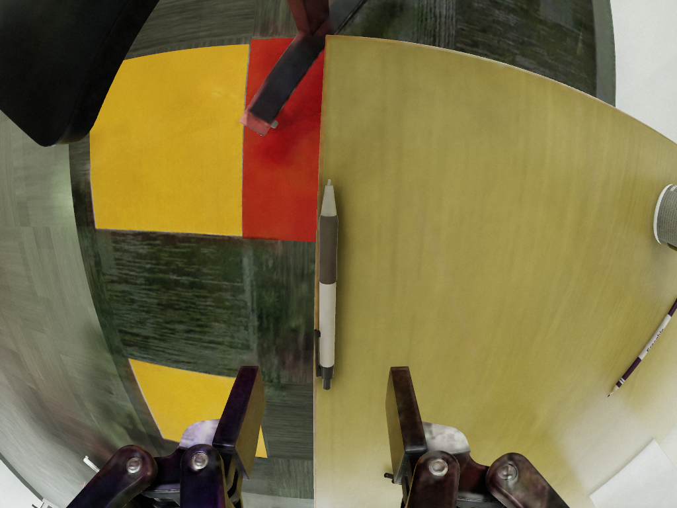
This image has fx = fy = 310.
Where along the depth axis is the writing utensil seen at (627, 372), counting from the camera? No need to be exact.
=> Close to 22 cm.
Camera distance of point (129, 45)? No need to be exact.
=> Approximately 9 cm.
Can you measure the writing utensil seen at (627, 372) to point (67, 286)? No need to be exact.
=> ~174 cm
